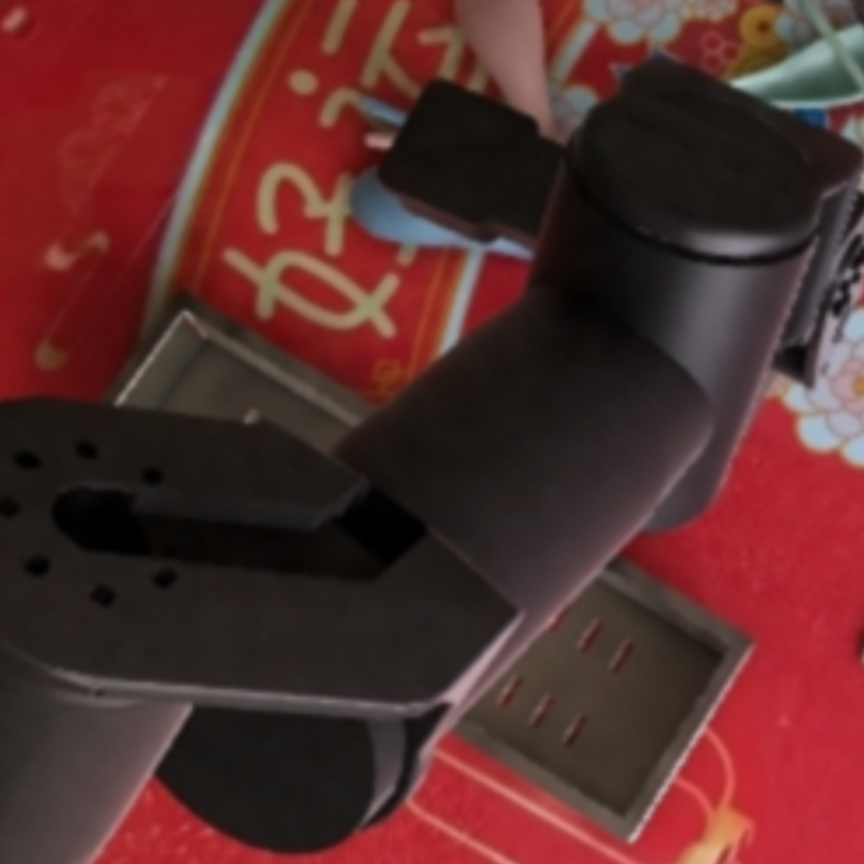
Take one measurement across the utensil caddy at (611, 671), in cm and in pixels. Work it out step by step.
Actual size ≈ 9.7 cm
Edge pixels: (538, 788), (667, 584)
Size in the image = √((667 − 538)² + (788 − 584)²) = 241 px
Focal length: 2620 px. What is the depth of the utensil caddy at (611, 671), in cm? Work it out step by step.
Depth = focal length × actual size ÷ size in the image = 2620 × 9.7 ÷ 241 = 105.5 cm
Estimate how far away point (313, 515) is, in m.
0.594
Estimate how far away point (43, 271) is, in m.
1.159
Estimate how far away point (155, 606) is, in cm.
55.2
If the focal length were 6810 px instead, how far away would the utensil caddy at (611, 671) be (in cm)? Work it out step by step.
Depth = focal length × actual size ÷ size in the image = 6810 × 9.7 ÷ 241 = 274.1 cm
